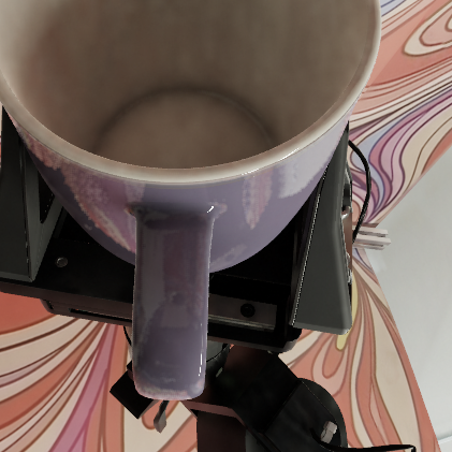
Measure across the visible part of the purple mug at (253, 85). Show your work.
True size ≈ 7.9 cm
Edges: (47, 184), (381, 25)
Apparent size = √((381 − 47)² + (184 − 25)²) = 370 px
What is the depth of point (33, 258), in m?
0.184
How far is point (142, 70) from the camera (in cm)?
19.2
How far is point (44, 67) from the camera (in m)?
0.151
